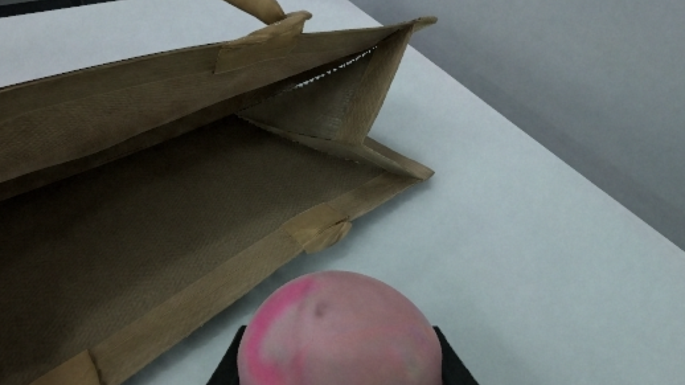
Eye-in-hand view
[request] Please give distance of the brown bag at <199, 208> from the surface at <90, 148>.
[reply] around 78 mm
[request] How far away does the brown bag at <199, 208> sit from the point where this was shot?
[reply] around 256 mm
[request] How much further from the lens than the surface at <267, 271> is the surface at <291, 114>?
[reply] around 66 mm
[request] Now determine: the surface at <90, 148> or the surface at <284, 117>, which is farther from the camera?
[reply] the surface at <284, 117>
